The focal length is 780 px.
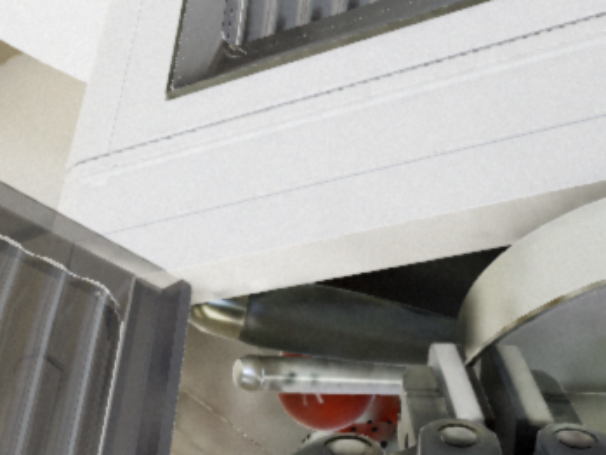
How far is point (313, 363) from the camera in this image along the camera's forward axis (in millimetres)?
227

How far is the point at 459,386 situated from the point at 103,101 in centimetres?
15.5

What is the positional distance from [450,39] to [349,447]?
0.118 m

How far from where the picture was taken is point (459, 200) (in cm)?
16.9

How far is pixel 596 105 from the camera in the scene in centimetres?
16.8

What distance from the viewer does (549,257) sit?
0.144 m

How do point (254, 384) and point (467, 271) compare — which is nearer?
point (254, 384)

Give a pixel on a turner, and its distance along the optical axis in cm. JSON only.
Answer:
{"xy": [384, 377], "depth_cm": 23.6}

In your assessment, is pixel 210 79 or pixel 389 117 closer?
pixel 389 117

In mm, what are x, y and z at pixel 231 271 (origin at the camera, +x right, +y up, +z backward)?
(-18, -11, -192)

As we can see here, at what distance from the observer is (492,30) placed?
0.633 feet

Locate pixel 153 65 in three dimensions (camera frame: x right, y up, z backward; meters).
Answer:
(-0.046, 0.050, -0.245)

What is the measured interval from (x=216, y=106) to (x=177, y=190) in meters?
0.028

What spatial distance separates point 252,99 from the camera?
0.709ft

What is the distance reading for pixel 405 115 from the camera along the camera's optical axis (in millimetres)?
190

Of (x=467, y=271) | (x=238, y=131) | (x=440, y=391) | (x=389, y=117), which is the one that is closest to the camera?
(x=440, y=391)

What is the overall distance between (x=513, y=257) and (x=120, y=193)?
0.114 meters

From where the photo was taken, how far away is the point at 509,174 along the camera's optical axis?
0.550ft
